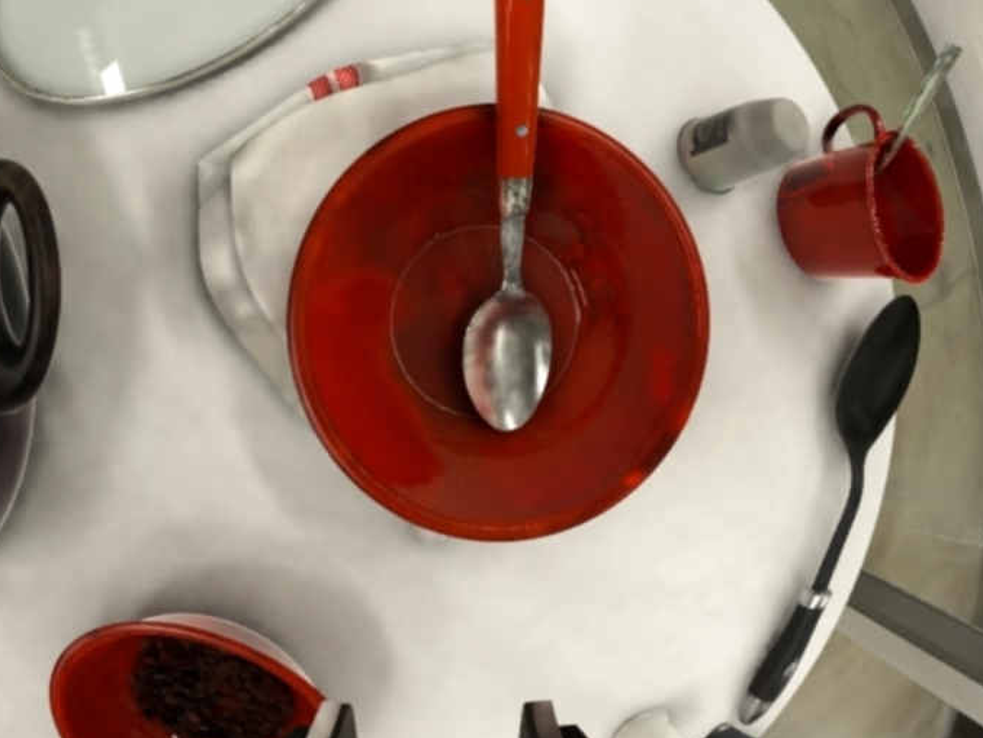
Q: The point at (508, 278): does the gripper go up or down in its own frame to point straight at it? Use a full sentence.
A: In the gripper's frame, the vertical direction toward the point at (508, 278) is up.
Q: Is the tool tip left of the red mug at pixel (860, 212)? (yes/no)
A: Yes
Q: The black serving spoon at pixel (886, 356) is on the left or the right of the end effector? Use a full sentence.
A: To bring the tool in line with the black serving spoon at pixel (886, 356), nudge it right.
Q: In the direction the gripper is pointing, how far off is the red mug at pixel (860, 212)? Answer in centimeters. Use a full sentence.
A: The remaining forward travel before the fingers are even with the red mug at pixel (860, 212) is 12.9 cm.
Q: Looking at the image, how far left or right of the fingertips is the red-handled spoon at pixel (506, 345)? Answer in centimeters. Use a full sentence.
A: Taken left-right from the claw, the red-handled spoon at pixel (506, 345) is located 2.6 cm right.
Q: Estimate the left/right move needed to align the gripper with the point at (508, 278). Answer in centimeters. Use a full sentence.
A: Relative to the jaws, the side-to-side position of the point at (508, 278) is 2.5 cm right.
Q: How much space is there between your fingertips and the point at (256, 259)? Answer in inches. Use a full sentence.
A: Measured at the fingertips, my distance to the point at (256, 259) is 7.2 in.
